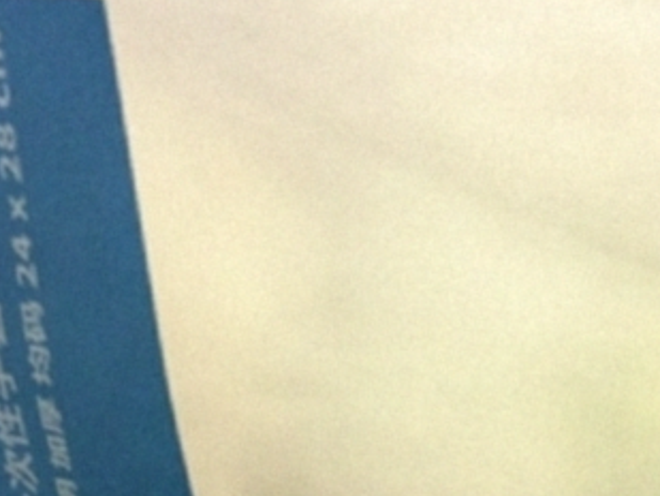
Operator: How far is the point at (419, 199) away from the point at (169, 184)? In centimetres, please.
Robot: 2.3
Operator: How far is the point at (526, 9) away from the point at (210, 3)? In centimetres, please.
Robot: 2.6
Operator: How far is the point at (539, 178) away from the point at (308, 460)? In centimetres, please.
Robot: 3.8
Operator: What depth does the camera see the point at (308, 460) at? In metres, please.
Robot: 0.107
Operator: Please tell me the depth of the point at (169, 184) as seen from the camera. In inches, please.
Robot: 3.9
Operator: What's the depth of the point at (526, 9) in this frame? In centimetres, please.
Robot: 8.8
